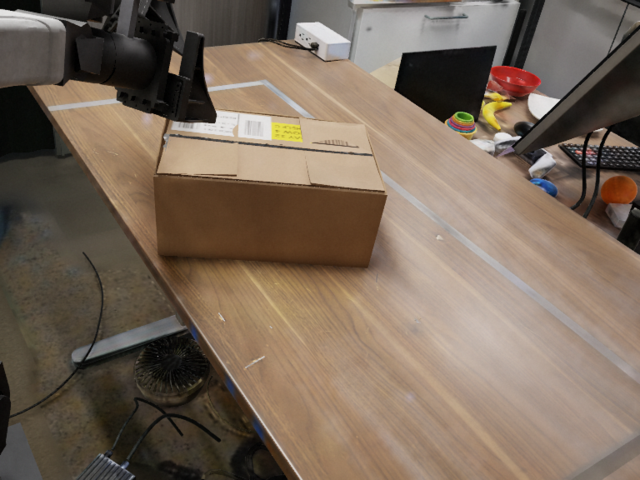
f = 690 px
Depth of the red bowl at pixel (x=517, y=86) from the viewer?
approximately 2040 mm
Is pixel (x=501, y=238) less than 2000 mm out from the lens? (Y/N)
Y
What is the distance between the camera and the banana at pixel (x=490, y=112)?
approximately 1921 mm
Where along the depth axis is the brown cardboard package at pixel (x=286, y=205), counting from the camera?
approximately 941 mm
I need to know which is nearer the camera, pixel (x=532, y=305) or pixel (x=390, y=437).
pixel (x=390, y=437)
Figure out the depth difference between pixel (x=508, y=144) and the closer pixel (x=267, y=132)
approximately 711 mm
The banana at pixel (x=490, y=112) and the brown cardboard package at pixel (x=286, y=205): distance?
approximately 1153 mm
